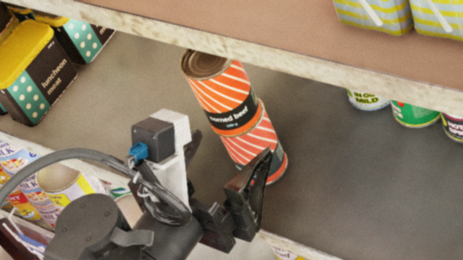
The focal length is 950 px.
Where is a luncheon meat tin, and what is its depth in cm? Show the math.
Pixel: (39, 66)
Endpoints: (2, 104), (57, 41)
Span in pixels = √((57 − 2)² + (104 − 41)²) = 84 px
Actual span ≈ 10.1 cm
Distance = focal length × actual span / span in pixels = 950 × 10.1 / 84 = 114.2 cm
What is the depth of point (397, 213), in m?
0.905
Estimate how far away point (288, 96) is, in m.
1.043
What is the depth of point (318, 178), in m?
0.962
